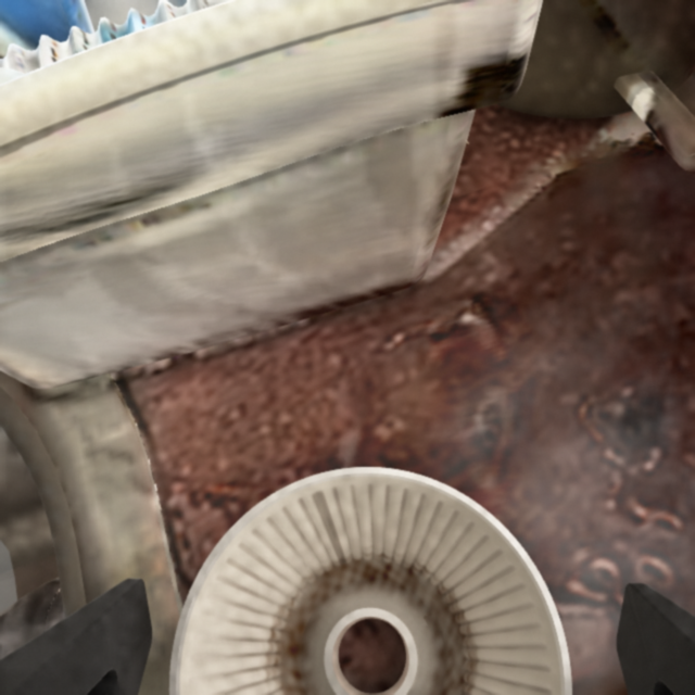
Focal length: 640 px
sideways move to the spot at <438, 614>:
13 millimeters right.
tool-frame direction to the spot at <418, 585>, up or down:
Down.
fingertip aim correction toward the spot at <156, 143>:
33 millimeters left and 77 millimeters up.
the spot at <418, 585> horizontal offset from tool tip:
9 millimeters right.
